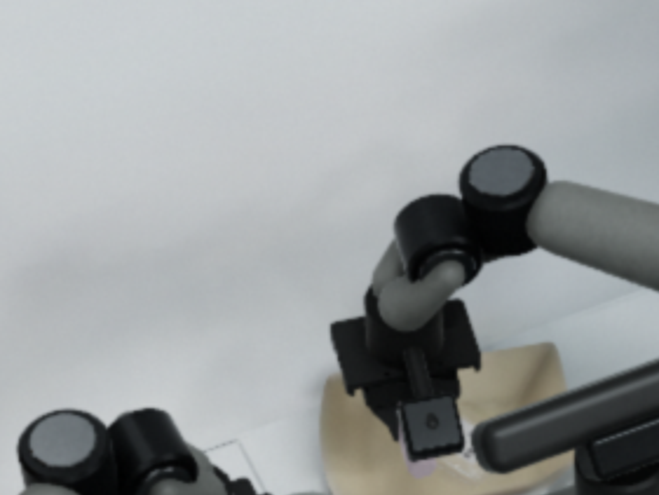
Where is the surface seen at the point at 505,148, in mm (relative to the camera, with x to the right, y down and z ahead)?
(127, -71, 4023)

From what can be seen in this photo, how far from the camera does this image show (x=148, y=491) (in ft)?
12.492

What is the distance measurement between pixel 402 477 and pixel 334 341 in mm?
164

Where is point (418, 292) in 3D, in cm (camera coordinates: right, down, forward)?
(6.4, 3.2, 403.4)

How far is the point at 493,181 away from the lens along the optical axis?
4.004 meters

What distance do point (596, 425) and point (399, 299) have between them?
606 millimetres

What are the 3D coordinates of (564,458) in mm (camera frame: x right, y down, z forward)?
(177, 159, 4207)

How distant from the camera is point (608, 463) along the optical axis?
3.450m

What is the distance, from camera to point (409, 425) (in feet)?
13.273

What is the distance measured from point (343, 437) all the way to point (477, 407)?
4.31 inches

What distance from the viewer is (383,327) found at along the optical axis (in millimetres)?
4071

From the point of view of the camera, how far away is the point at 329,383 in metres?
4.261

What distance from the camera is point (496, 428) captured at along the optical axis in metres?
3.445

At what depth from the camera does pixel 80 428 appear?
3.782 meters

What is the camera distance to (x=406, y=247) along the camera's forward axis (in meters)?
4.030
